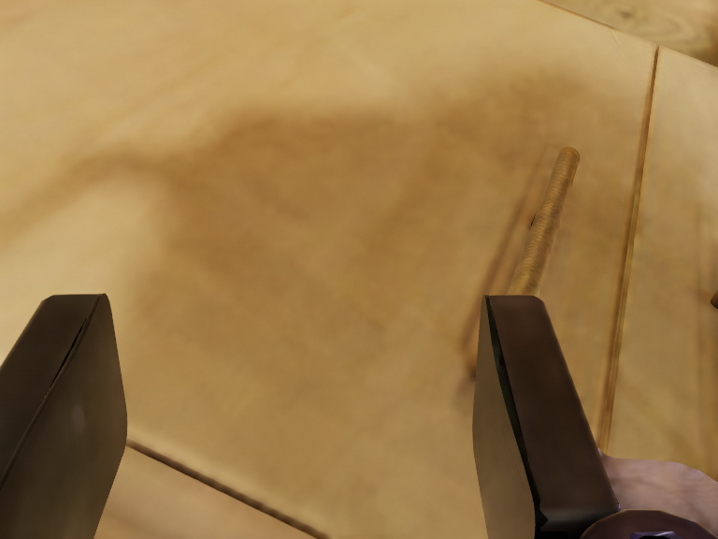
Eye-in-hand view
<question>Give the along-axis distance from the fingertip plane to the point at (452, 235). (Unit: inches) Answer in JSON.</question>
<answer>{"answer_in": 10.1}</answer>
<question>how far is the point at (184, 79) in front of gripper along the direction its pointing
(Unit: inches) Answer in JSON.</question>
<answer>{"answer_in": 13.4}</answer>
<question>Does the hand have to go higher or lower in its camera image to point at the point at (187, 441)? Answer in JSON.</question>
<answer>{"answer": "down"}</answer>
<question>What's the approach-axis offset to the point at (187, 441) from the fingertips? (Unit: inches) Answer in JSON.</question>
<answer>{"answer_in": 4.1}</answer>
<question>If you want to line up with the point at (452, 235), is it a left or a right move? Answer in JSON.</question>
<answer>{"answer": "right"}</answer>
<question>gripper to the point at (187, 441): go left or go right? Answer in JSON.</question>
<answer>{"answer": "left"}</answer>
<question>Do we move right or left to line up with the point at (184, 79)? Answer in JSON.</question>
<answer>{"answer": "left"}</answer>
